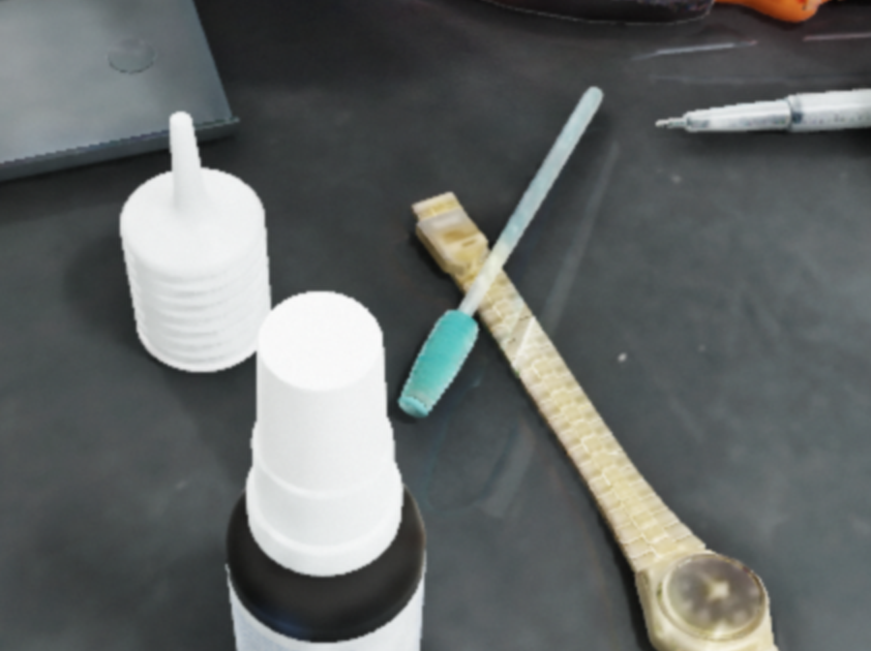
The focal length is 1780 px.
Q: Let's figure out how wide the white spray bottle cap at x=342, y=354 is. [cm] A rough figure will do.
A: roughly 2 centimeters
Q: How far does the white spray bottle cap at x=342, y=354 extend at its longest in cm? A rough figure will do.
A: roughly 3 centimeters
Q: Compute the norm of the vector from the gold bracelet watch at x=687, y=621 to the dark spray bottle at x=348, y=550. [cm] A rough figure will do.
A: roughly 9 centimeters
